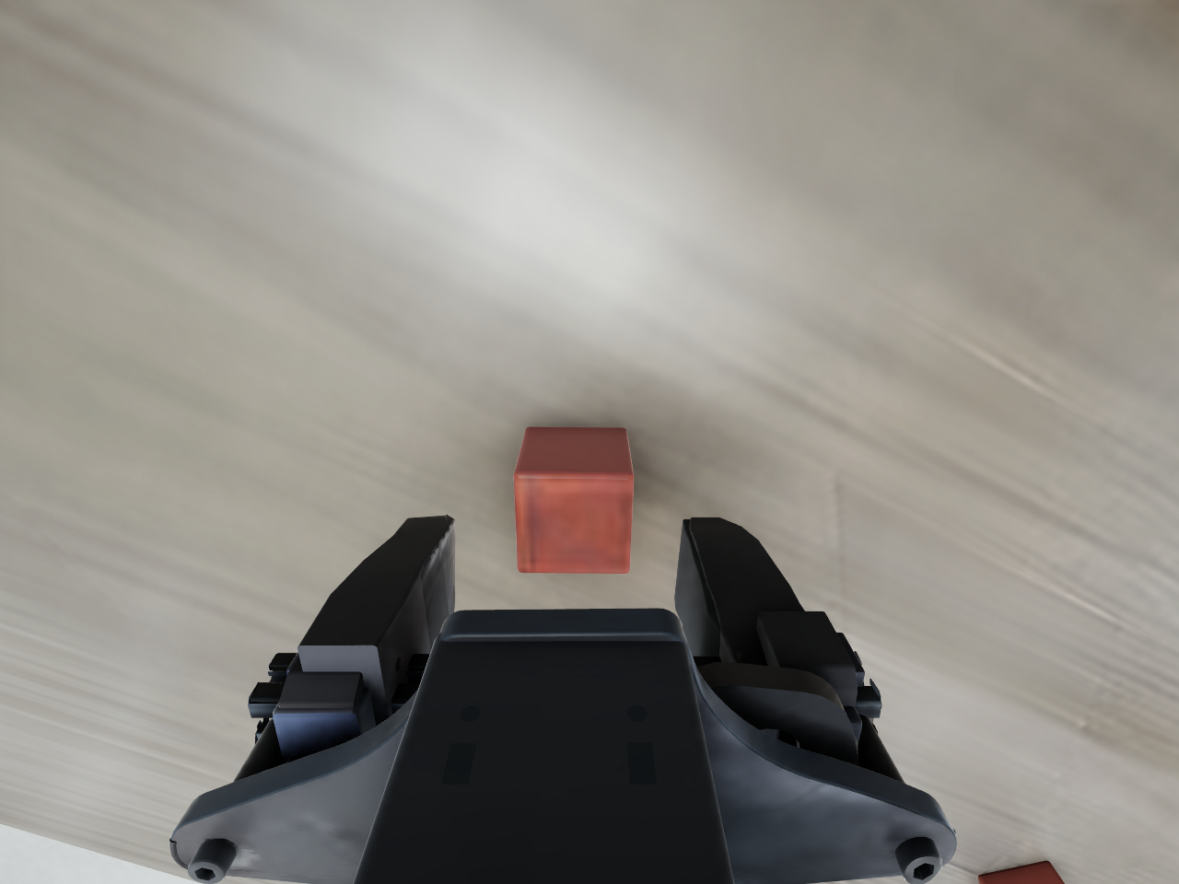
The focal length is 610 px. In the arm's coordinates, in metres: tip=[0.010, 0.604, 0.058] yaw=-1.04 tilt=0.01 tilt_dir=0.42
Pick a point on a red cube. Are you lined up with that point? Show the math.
Red cube: pixel (589, 529)
Where the gripper would land: (570, 533)
Offset right in the picture ≈ 0.005 m
Offset up in the picture ≈ 0.002 m
Picture right, in the arm's axes = (cos(yaw), sin(yaw)) = (cos(-1.04), sin(-1.04)) = (0.506, -0.862)
Picture up, in the arm's axes = (-sin(yaw), cos(yaw)) = (0.862, 0.506)
Move = offset right × picture right + offset up × picture up = 0.005 × (0.506, -0.862) + 0.002 × (0.862, 0.506) = (0.004, -0.003) m
Goal = tip + move = (0.010, 0.604) + (0.004, -0.003) = (0.014, 0.601) m
Length of the move = √(0.004² + (-0.003)²) = 0.005 m
Lined up (within 0.02 m)? 0.005 < 0.02, so yes
